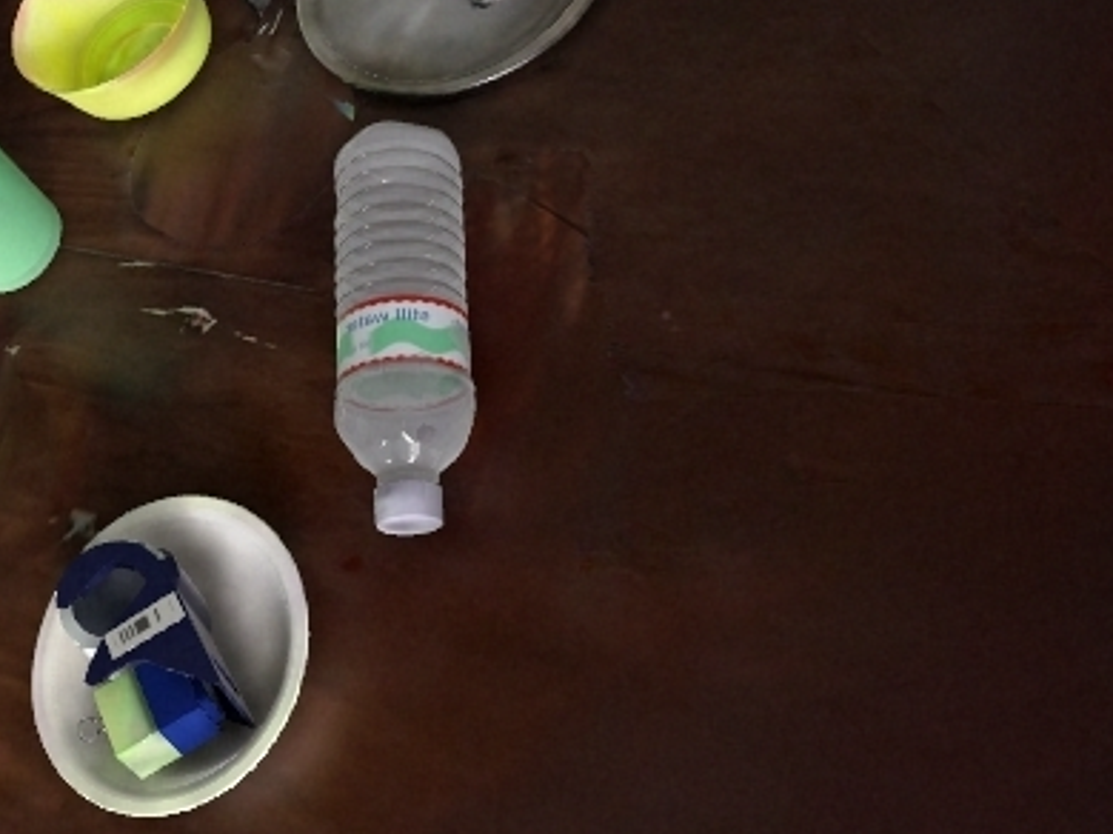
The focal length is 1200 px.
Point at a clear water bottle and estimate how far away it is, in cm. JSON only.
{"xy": [418, 415], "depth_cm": 51.6}
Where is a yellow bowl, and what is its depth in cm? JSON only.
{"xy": [104, 58], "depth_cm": 75.1}
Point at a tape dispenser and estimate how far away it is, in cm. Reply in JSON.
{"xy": [161, 615], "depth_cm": 50.9}
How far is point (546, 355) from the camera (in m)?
0.571
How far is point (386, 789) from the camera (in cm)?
50.9
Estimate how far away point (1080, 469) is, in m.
0.475
